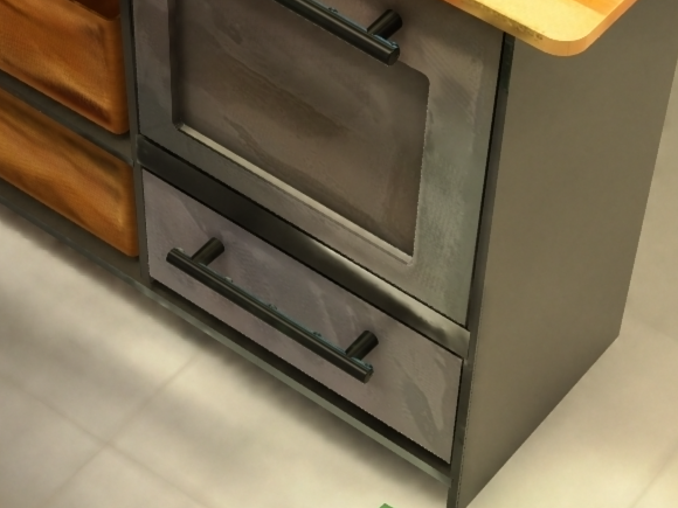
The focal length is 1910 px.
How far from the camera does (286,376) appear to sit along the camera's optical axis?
5.363ft

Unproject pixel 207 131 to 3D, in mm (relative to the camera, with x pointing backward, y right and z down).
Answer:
(-1506, -104, -97)

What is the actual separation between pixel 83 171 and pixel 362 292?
0.323m

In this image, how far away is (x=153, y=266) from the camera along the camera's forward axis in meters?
1.672

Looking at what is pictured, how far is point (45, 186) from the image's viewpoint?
173.3cm

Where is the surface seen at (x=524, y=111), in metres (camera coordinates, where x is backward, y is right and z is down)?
(-1.280, 0.125, -0.096)

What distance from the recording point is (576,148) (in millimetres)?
1404

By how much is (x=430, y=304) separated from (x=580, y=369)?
30.9 centimetres

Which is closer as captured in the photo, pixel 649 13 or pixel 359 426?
pixel 649 13

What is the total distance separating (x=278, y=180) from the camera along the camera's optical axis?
147.8cm

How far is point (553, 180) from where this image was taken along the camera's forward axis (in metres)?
1.395

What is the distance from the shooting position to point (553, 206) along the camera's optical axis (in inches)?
56.04

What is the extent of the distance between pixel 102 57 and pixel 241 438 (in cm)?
35.7

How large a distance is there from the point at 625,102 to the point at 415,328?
0.775ft

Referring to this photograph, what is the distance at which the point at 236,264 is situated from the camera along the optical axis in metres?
1.582

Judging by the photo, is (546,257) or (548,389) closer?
(546,257)

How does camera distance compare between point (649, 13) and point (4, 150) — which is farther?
point (4, 150)

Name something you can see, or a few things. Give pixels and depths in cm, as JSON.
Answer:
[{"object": "drawer", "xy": [316, 307], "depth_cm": 154.4}]
